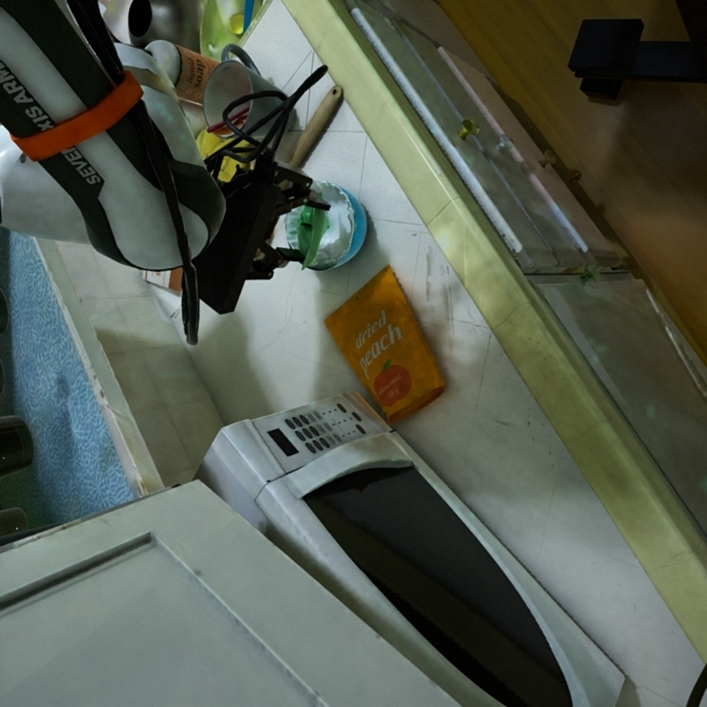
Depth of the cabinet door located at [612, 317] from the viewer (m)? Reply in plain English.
0.934 m.
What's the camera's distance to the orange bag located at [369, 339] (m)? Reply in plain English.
I'd say 0.767 m.
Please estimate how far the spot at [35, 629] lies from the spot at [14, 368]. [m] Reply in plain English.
It's about 0.383 m.
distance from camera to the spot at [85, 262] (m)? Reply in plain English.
Somewhere near 0.991 m.
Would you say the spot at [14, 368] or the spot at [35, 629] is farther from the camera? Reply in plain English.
The more distant is the spot at [14, 368].
